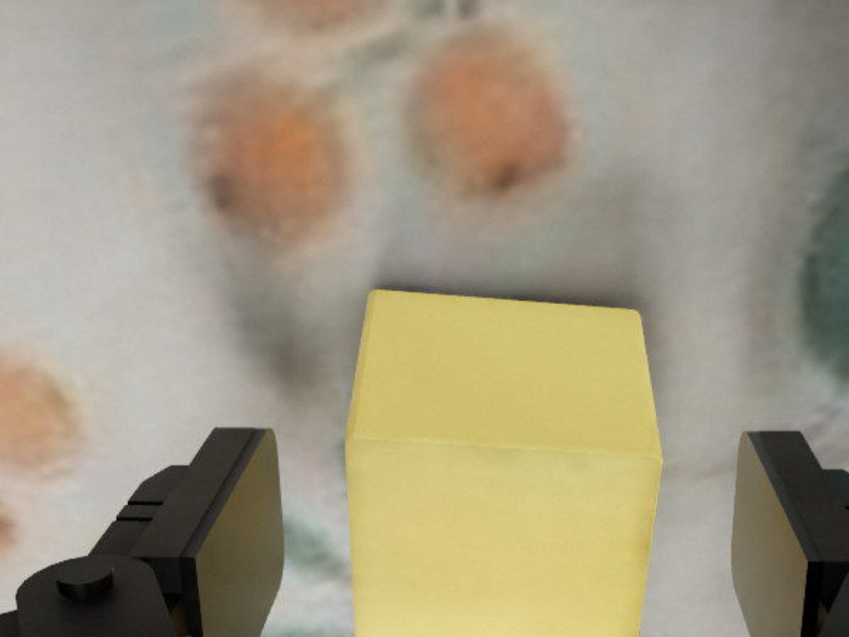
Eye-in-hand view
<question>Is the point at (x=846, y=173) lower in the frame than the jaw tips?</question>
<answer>no</answer>
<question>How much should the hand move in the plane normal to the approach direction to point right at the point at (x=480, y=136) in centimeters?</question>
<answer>left 0.3; up 4.4</answer>
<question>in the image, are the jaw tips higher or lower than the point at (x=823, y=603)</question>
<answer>higher</answer>
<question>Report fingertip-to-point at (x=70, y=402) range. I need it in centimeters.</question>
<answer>6.6</answer>
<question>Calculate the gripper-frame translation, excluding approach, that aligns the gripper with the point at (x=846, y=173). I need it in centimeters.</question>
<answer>right 4.3; up 3.9</answer>
